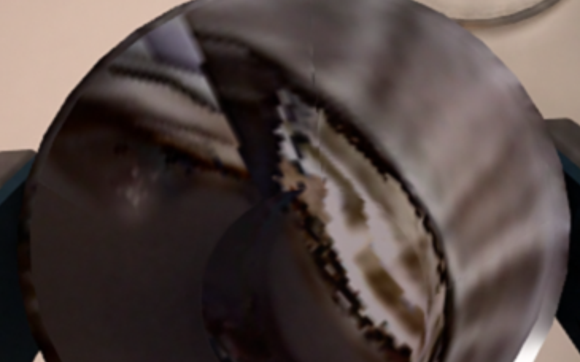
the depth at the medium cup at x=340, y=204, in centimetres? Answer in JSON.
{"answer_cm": 12.4}

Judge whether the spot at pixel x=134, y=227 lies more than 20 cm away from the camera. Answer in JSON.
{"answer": false}

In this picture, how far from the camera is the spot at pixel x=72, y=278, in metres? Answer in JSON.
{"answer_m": 0.082}

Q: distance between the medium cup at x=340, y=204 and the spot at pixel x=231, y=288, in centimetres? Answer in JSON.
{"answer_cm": 2.5}

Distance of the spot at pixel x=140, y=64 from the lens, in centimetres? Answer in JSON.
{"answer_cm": 8.8}

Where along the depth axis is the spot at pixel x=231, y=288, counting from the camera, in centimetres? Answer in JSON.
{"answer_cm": 12.0}

